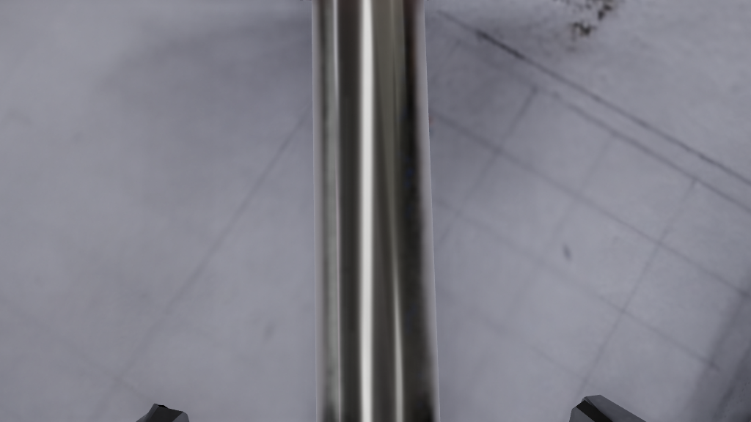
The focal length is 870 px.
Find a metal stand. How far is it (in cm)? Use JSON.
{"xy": [352, 209], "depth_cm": 13.1}
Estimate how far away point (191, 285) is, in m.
0.211
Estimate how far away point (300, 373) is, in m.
0.206
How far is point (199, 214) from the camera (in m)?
0.215
